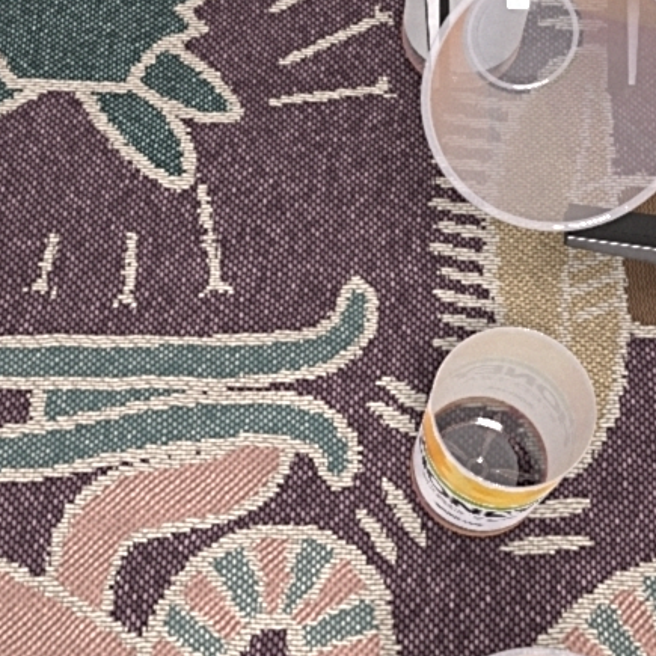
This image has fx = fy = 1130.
From the look of it, the frosted clear cup at (537,70) is 45.3 centimetres from the camera.
Measured in 3D, the distance from point (287,419) to the frosted clear cup at (537,70) is 18.9 centimetres.
Point (287,419) has a depth from the camera of 51.2 centimetres.
Taking depth into account, point (98,478) and point (288,202) are 15.6 centimetres apart.
The distance separating point (426,258) and point (652,513) is roughly 15.3 centimetres.
Point (186,150) sits 55.3 centimetres from the camera.
